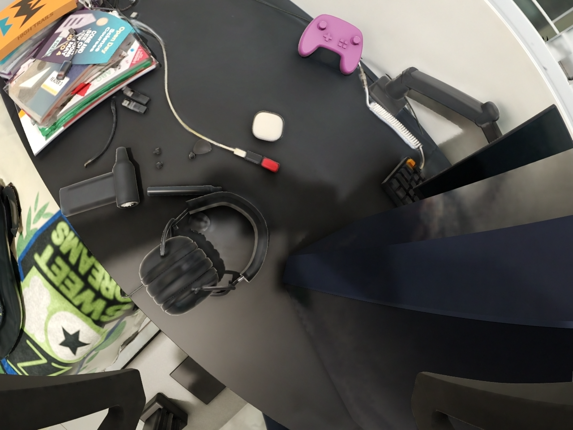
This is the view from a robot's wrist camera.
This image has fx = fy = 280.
1. How much lateral travel brings the tool tip in line with the black headphones @ (169, 281)?
[1] 6.0 inches left
[2] 6.0 inches right
[1]
2. Report the distance the black headphones @ (169, 281) lies ahead of the fingertips along the gripper's heading.
[1] 38.0 inches
[2] 16.2 inches
[3] 24.8 inches
[4] 10.6 inches
[4]
3. Would you say the slim black cylinder is less than 10 inches from the gripper's fingertips?
[1] Yes
[2] No
[2]
4. How far is the black handheld air blower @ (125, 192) displaced sideways from the gripper fingers?
[1] 9.9 inches right
[2] 9.9 inches left
[2]
